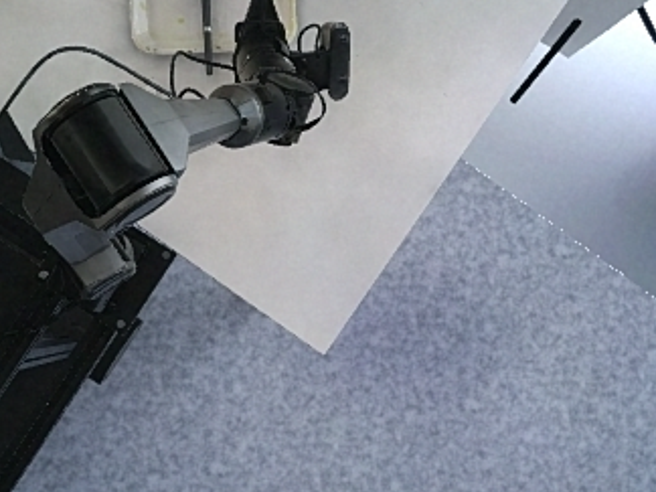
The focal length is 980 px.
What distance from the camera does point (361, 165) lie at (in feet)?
3.873

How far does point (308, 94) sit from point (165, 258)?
12.45 inches

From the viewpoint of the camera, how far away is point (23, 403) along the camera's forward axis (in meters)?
1.602

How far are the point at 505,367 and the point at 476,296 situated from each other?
0.488ft

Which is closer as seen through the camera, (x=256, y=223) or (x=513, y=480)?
(x=256, y=223)

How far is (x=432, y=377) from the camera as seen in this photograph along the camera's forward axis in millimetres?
1908

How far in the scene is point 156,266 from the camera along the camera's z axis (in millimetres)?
1131

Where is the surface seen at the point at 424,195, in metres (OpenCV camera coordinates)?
(0.116, -0.061, 1.186)

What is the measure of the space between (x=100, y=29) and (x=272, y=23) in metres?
0.237

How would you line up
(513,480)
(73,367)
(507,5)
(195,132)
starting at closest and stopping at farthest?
(195,132) < (73,367) < (507,5) < (513,480)

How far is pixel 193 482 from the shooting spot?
184.6 cm

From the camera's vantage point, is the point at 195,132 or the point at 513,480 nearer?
the point at 195,132

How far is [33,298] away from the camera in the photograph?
1122 mm

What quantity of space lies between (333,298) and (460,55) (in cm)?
33.8

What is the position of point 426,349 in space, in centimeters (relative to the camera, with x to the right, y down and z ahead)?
(19.1, 20.1, 191.1)

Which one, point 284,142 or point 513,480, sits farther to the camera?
point 513,480

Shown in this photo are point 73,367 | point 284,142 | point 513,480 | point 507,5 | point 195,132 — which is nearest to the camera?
point 195,132

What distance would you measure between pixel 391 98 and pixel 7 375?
0.555 metres

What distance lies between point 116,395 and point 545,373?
83.1 centimetres

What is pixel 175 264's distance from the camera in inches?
73.69

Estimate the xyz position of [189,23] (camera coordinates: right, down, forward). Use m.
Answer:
(-0.166, -0.267, 1.169)

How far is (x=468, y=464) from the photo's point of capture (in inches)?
74.93

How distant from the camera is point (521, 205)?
6.403 ft
